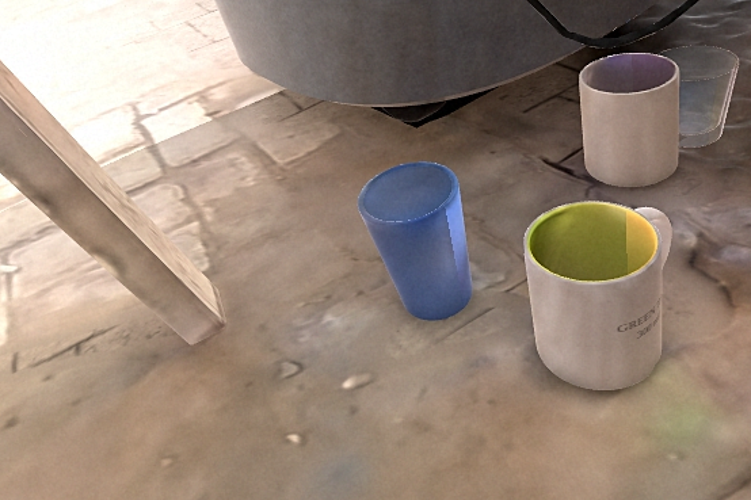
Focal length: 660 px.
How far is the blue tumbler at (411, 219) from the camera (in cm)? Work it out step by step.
Actual span: about 12.3 cm
Opposite edges: (403, 163), (426, 319)
Span in pixels = sqrt((426 - 403)^2 + (319 - 163)^2) = 158 px
Depth = focal length * actual span / span in pixels = 660 * 12.3 / 158 = 51.4 cm
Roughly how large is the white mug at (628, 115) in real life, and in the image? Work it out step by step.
Actual span: about 12.4 cm
Opposite edges: (628, 53), (628, 186)
Span in pixels = 186 - 53 = 133 px
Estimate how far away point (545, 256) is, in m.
0.461
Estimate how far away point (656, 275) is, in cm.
39.6
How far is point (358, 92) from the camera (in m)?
0.688
